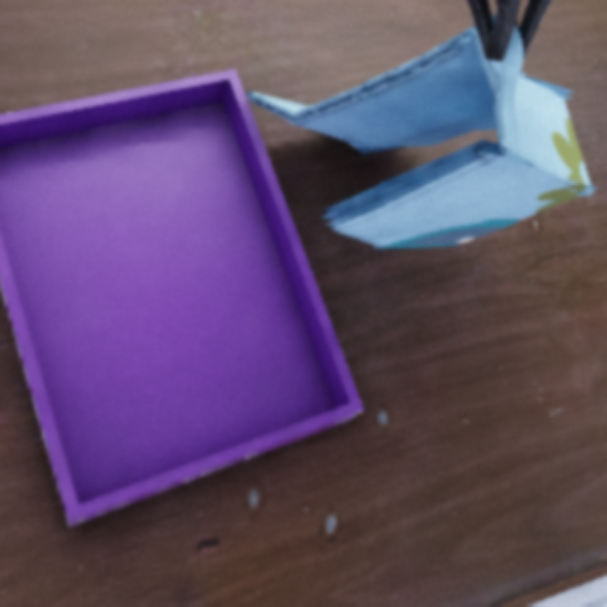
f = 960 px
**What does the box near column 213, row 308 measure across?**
8 inches

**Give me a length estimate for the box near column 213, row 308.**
12 inches

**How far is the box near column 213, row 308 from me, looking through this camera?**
29 inches

